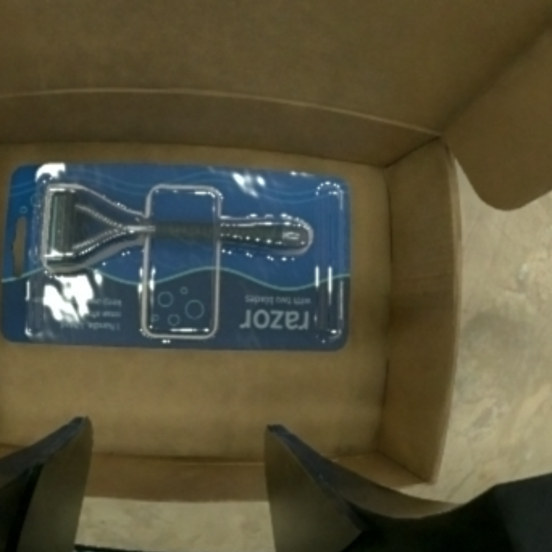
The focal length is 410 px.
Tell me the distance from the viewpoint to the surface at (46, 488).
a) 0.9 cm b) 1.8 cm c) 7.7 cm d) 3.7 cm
c
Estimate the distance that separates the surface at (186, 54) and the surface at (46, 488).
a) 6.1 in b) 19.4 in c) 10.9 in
a
